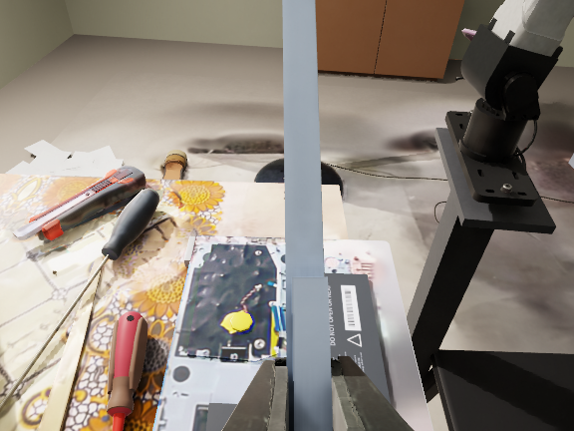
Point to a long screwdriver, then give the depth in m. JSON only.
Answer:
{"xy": [124, 234], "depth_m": 0.470}

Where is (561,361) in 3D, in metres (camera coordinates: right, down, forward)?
(0.504, 0.268, 0.822)

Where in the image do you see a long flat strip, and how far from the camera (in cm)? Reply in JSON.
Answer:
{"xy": [75, 340], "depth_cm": 39.5}

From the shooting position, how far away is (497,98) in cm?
48.7

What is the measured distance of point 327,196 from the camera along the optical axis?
1.871 ft

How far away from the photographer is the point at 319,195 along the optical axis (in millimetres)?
101

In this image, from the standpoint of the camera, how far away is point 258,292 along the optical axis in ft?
1.415

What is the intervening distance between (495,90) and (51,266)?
20.06 inches

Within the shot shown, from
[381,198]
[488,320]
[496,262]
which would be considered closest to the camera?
[488,320]

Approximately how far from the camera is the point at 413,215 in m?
1.939

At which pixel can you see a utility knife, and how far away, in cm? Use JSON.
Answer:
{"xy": [104, 190], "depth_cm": 53.2}

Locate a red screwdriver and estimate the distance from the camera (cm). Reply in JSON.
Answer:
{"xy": [128, 349], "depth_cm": 36.5}

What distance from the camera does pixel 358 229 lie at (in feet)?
6.082

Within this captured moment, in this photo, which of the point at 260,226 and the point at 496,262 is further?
the point at 496,262

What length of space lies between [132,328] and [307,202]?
327 millimetres

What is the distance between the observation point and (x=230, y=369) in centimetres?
37.2

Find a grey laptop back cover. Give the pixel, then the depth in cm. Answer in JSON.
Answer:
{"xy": [307, 211], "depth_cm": 9.9}

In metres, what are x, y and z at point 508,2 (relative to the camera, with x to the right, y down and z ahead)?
(0.230, -0.220, 0.463)

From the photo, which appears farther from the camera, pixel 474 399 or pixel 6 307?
pixel 474 399

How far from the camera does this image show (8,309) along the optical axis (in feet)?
1.380

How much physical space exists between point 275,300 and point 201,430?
0.436 ft

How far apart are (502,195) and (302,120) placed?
46.2 cm
